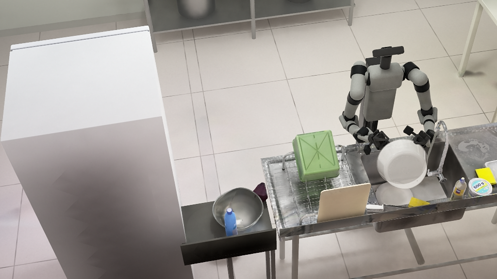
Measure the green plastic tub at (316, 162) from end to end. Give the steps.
Real size ≈ 27.1 cm
Endpoints: (311, 132), (320, 179)
Size in the image = √((320 - 311)² + (179 - 132)²) = 48 px
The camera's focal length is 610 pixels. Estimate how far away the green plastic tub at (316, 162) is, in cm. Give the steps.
Depth = focal length × real size / size in the image = 610 × 27.1 / 48 = 344.4 cm
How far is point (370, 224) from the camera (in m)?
4.105
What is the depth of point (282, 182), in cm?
352.8
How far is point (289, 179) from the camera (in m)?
3.543
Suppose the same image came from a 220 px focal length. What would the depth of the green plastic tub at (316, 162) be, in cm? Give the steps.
Depth = focal length × real size / size in the image = 220 × 27.1 / 48 = 124.2 cm
